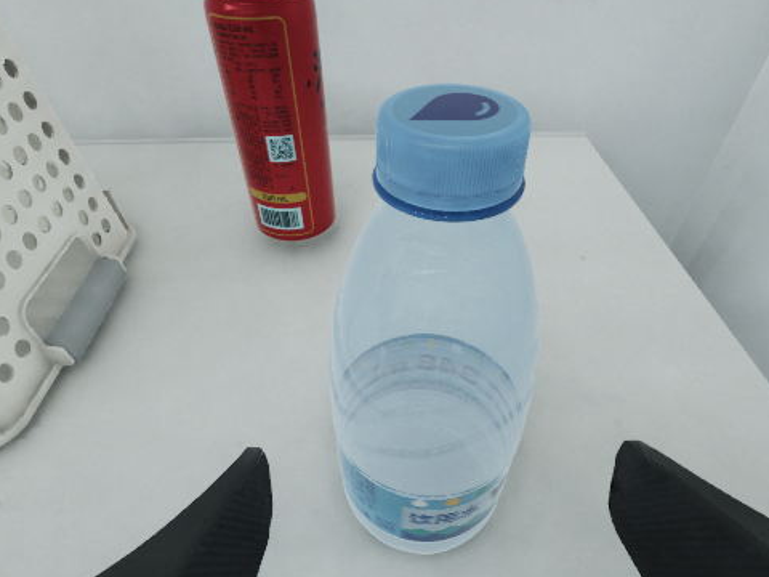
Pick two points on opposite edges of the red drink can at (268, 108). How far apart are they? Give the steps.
True size ~ 5.4 cm
Edges: (229, 112), (324, 103)
Size in the image = sqrt((324 - 229)**2 + (112 - 103)**2) = 95 px
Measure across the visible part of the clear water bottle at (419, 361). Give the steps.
True size ~ 5.4 cm
Edges: (330, 354), (534, 370)
Size in the image = sqrt((534 - 330)**2 + (370 - 354)**2) = 205 px
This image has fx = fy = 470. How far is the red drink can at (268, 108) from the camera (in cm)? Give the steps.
Depth = focal length * true size / size in the image = 470 * 5.4 / 95 = 26.7 cm
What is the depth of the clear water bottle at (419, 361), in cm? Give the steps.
Depth = focal length * true size / size in the image = 470 * 5.4 / 205 = 12.4 cm
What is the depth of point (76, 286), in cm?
29.7
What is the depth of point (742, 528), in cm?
8.2
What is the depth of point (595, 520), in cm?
19.6
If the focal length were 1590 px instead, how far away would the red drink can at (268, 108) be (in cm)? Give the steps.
Depth = focal length * true size / size in the image = 1590 * 5.4 / 95 = 90.4 cm
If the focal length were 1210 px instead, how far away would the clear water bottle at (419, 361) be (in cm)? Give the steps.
Depth = focal length * true size / size in the image = 1210 * 5.4 / 205 = 31.9 cm
